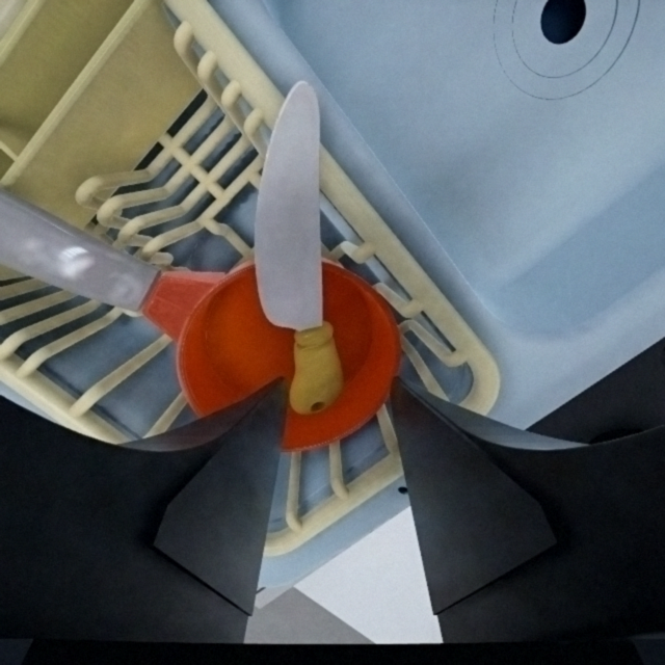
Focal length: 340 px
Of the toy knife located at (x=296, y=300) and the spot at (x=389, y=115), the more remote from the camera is the spot at (x=389, y=115).
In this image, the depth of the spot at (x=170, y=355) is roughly 18.2 centimeters.
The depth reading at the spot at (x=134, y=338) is 17.3 centimeters.
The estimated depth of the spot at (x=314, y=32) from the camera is 14.1 centimeters.
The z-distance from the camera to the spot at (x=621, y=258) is 13.7 centimeters.
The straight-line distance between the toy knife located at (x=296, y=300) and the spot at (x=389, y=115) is 9.7 centimeters.
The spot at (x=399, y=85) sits 14.9 centimeters from the camera.
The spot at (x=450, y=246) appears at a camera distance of 16.8 centimeters.
